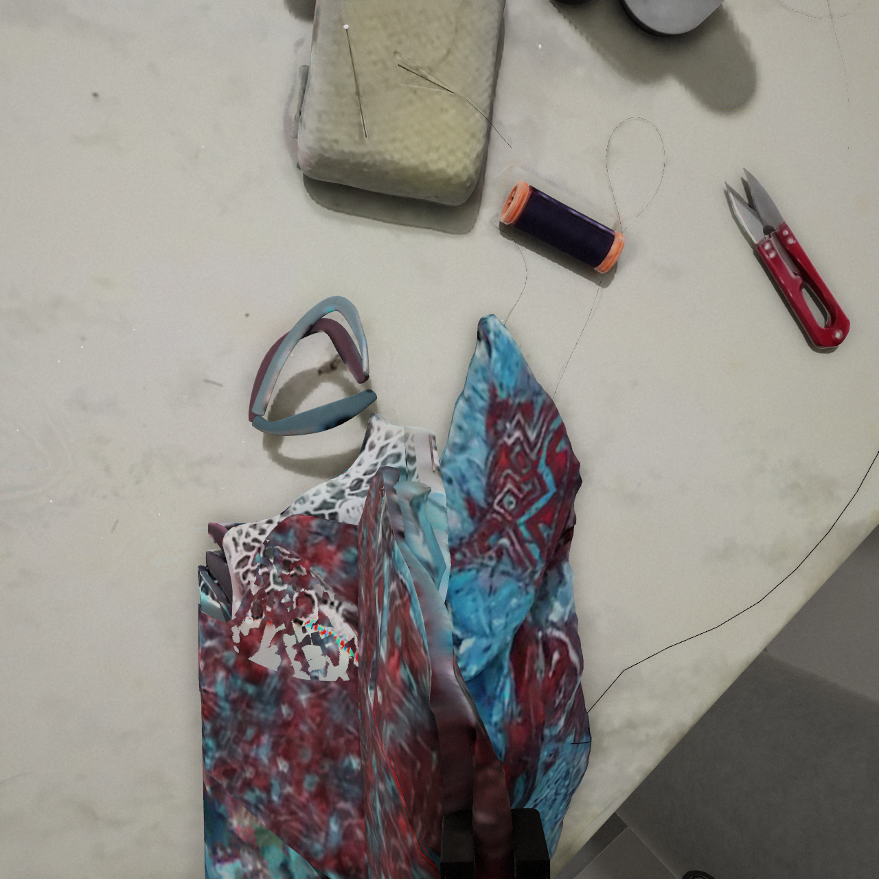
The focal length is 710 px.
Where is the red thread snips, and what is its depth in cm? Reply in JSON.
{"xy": [786, 262], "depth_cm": 37.6}
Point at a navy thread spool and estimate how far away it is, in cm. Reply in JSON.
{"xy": [549, 219], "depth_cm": 32.6}
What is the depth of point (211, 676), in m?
0.28
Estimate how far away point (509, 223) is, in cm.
33.1
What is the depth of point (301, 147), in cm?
29.4
